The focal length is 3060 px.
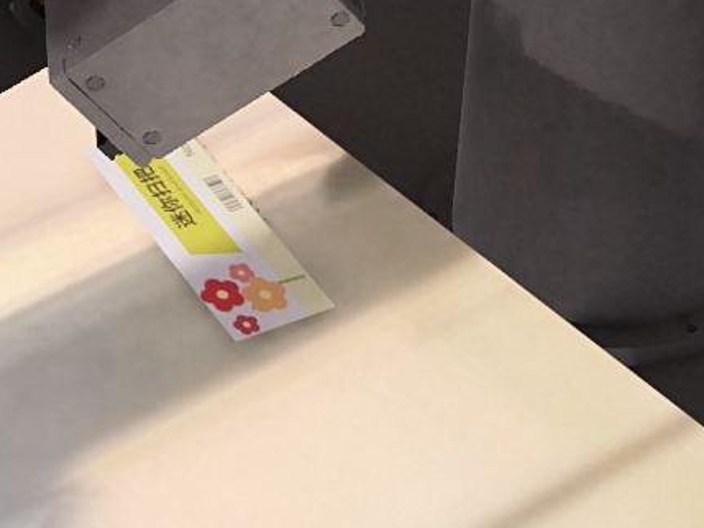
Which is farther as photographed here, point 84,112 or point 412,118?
point 412,118

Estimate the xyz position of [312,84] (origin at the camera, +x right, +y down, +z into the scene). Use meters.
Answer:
(-0.022, -0.100, 1.710)

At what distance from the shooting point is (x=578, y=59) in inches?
57.03

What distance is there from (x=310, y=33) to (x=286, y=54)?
0.01m

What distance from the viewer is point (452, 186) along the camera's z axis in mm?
1630

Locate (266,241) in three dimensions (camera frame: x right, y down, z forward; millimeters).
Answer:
(-31, -8, 1110)

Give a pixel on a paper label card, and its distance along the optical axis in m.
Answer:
[256,299], 1.086 m

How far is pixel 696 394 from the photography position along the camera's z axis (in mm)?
1534

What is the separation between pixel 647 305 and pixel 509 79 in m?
0.15

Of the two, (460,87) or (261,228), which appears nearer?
(261,228)

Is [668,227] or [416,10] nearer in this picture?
[668,227]

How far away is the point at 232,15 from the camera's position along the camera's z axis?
0.87 meters

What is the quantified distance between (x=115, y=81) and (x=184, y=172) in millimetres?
255

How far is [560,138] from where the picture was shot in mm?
1482

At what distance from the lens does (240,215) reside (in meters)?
1.12

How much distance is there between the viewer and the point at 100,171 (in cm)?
113.5

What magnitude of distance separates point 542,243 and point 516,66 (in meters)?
0.10

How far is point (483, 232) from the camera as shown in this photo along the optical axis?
1557 millimetres
